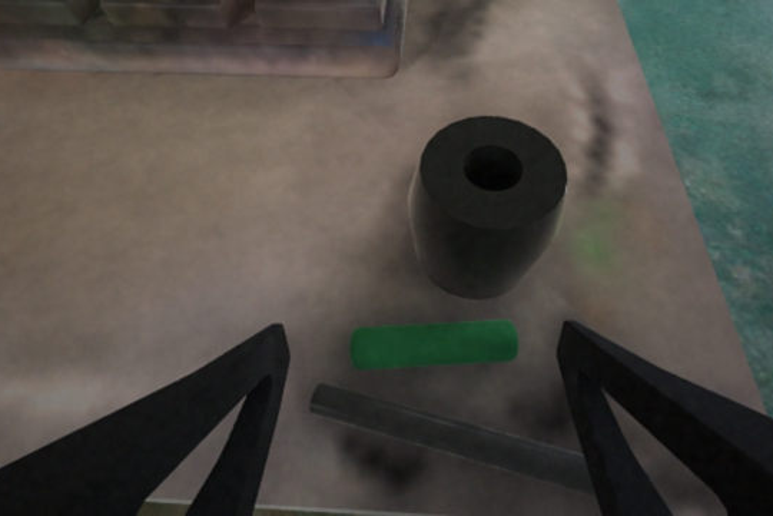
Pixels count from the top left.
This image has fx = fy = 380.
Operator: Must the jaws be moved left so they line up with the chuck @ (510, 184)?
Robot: No.
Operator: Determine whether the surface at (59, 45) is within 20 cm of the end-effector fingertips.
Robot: No.
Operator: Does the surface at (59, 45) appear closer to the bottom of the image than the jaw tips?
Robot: No.
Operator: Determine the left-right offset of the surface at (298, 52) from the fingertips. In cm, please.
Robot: 6 cm to the left.
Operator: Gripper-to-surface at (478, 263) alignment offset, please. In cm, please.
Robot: 2 cm to the right, 2 cm up.
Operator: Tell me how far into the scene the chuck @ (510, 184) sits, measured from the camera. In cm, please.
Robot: 13 cm.
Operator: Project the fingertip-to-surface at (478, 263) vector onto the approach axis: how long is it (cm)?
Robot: 1 cm.
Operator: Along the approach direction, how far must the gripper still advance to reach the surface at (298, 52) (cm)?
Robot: 13 cm.
